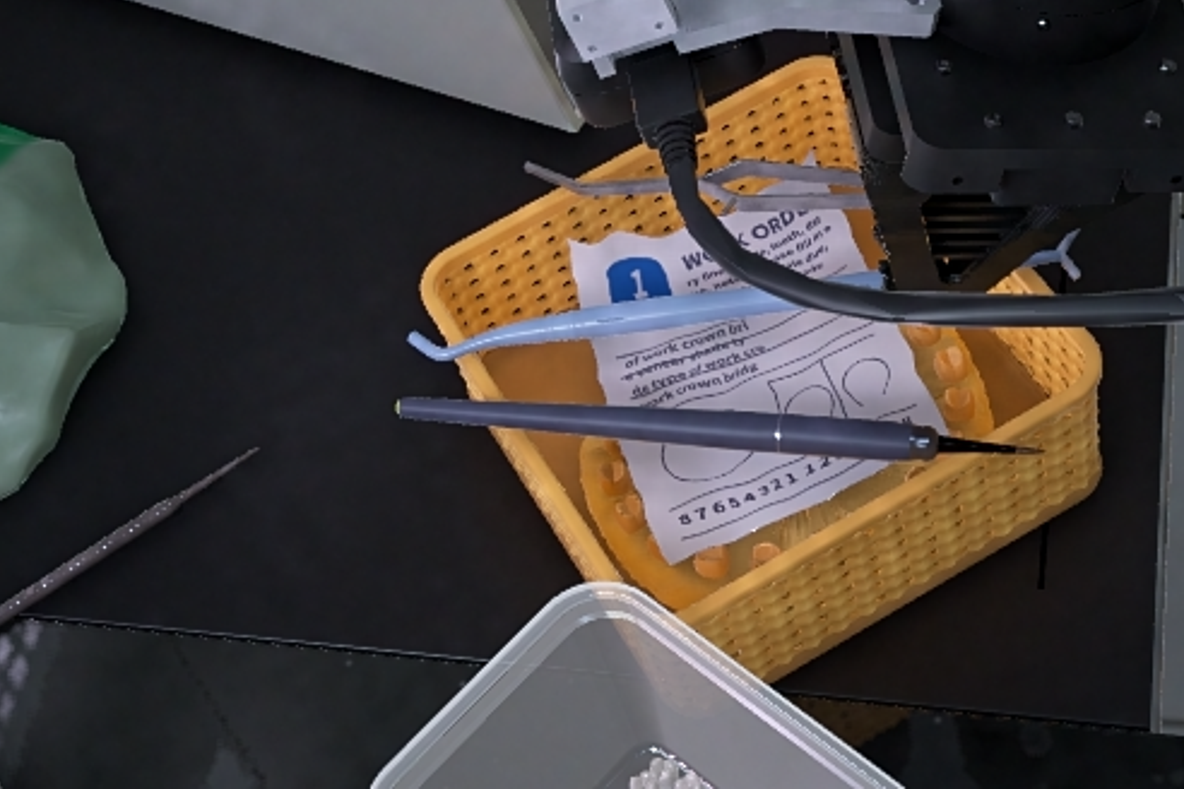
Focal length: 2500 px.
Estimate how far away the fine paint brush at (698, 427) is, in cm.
60.0
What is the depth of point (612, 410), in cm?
59.5
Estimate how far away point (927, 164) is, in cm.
48.4
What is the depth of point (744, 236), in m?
0.66
